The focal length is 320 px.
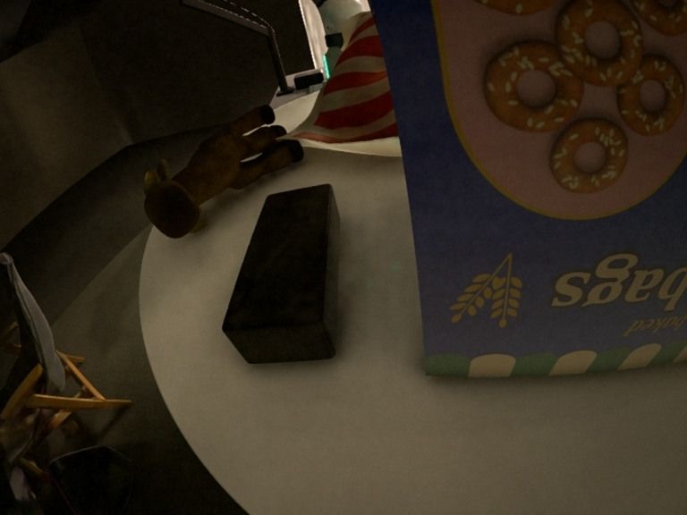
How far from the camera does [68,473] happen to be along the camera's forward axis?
823 millimetres

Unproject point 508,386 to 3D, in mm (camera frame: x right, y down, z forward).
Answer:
(73, 57, 123)

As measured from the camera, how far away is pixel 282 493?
0.352 feet

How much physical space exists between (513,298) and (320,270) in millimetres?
94

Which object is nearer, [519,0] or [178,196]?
[519,0]

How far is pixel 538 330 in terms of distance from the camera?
9.9 cm

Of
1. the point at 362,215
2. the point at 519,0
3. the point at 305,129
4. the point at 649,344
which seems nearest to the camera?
the point at 519,0

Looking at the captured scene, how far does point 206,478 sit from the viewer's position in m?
1.01

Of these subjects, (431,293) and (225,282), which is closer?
(431,293)

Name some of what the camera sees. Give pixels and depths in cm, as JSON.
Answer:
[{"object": "brown plush toy", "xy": [178, 209], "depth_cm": 20.3}, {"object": "chair", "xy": [39, 369], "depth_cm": 86.8}, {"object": "small dark rectangular block", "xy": [292, 291], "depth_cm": 15.2}]

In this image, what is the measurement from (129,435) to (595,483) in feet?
5.83

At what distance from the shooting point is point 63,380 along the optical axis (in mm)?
1082

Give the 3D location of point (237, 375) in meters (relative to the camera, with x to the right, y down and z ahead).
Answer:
(-0.056, 0.062, 0.157)

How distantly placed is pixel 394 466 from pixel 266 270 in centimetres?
11.4

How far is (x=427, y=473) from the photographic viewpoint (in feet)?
0.34

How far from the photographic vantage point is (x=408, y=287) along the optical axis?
18.1 centimetres

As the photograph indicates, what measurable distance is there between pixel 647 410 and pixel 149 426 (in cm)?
172.4

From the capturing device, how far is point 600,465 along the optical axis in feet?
0.27
